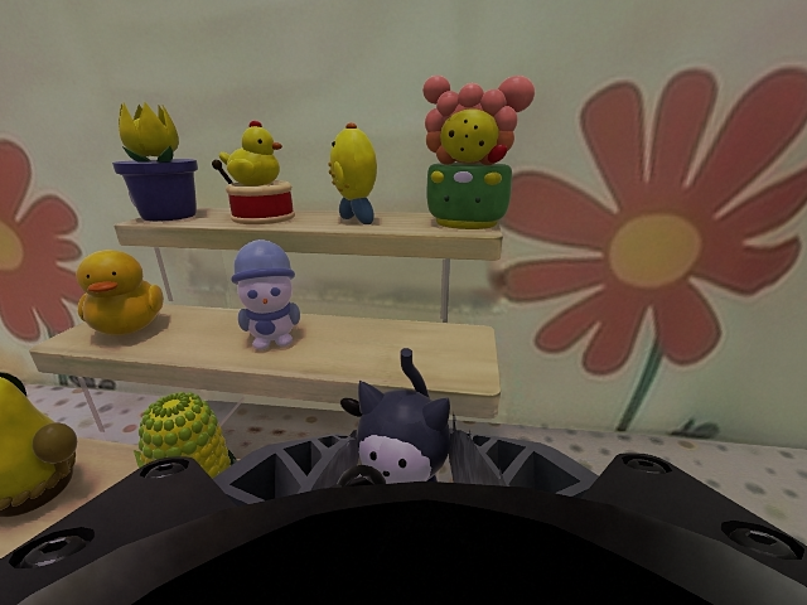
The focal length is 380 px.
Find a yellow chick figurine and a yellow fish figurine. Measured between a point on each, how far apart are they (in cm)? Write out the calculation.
Yellow chick figurine: at (264, 203), depth ≈ 19.4 cm
Yellow fish figurine: at (347, 146), depth ≈ 18.1 cm
Difference across the image ≈ 5.0 cm
Depth difference = 19.4 − 18.1 = 1.3 cm
Total distance = √(difference across the image² + depth difference²) = √(5.0² + 1.3²) = 5.2 cm
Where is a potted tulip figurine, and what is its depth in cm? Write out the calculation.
Pixel: (148, 180)
Opposite edges: (155, 113), (155, 221)
Apparent span = 221 − 113 = 108 px
Actual span ≈ 5.4 cm
Distance from the camera = focal length × actual span ÷ apparent span = 380 × 5.4 ÷ 108 = 19.0 cm
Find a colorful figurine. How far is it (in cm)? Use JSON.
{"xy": [460, 188], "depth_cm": 17.6}
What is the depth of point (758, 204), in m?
0.19
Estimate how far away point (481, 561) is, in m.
0.02
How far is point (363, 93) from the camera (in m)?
0.21
